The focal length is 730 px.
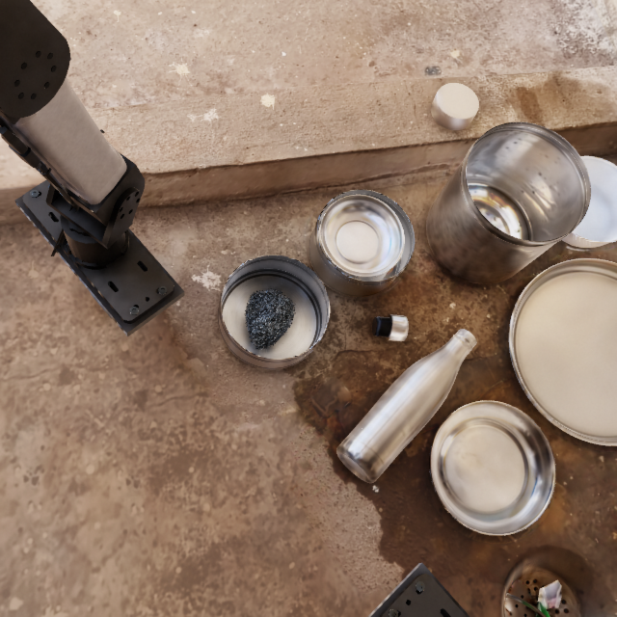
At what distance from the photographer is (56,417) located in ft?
3.018

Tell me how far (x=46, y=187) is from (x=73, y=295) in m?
0.185

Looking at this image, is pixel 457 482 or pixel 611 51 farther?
pixel 611 51

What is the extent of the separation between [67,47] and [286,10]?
0.860 m

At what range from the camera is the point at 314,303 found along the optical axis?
1.032 m

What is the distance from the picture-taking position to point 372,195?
3.400ft

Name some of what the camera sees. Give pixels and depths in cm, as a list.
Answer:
- tall steel container [521, 163]: 105.3 cm
- small steel lid [448, 101]: 105.0 cm
- bottle cap [398, 330]: 100.8 cm
- steel water bottle [391, 436]: 92.7 cm
- small crumpled wrapper [546, 594]: 100.7 cm

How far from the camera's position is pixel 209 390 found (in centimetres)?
96.9

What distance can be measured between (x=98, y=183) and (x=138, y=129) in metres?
0.341

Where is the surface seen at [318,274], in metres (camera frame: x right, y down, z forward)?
(0.014, -0.049, 1.033)

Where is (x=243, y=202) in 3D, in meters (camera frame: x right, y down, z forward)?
(-0.095, -0.155, 1.065)

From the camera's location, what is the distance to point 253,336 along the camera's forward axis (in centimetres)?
97.0

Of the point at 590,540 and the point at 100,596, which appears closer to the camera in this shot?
the point at 100,596

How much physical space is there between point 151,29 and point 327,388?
2.201 feet

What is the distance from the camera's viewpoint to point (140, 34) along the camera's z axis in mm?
1195

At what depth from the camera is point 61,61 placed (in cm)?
48.4

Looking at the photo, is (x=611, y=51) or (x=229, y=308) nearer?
(x=229, y=308)

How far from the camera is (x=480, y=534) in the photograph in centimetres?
98.0
